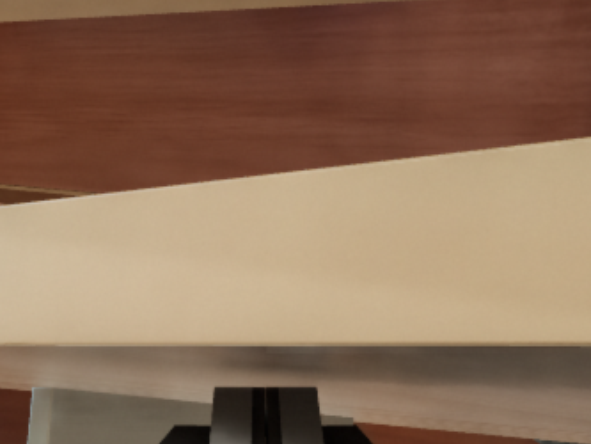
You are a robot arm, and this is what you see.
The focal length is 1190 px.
> Is it the surface at <34, 93> or the surface at <352, 254> that's farther from the camera? Use a full sentence.
Of the surface at <34, 93> and the surface at <352, 254>, the camera is farther from the surface at <34, 93>.
> The surface at <261, 299> is less than 5.9 centimetres from camera, true? True or false?
false
> Tell me how far into the scene the surface at <488, 366> sits, measured from the camera. Use a full sentence.
The camera's distance to the surface at <488, 366> comes out to 13.0 centimetres.
> At what distance from the camera does the surface at <231, 2> appear? Use a full sentence.
The camera sees the surface at <231, 2> at a depth of 12.5 centimetres.
> Give the depth of the surface at <480, 238> relative to the camera. Use a full sentence.
From the lens, the surface at <480, 238> is about 10.8 centimetres away.
> From the viewpoint of this shot, is the surface at <430, 299> under 20 centimetres away? True or false?
true
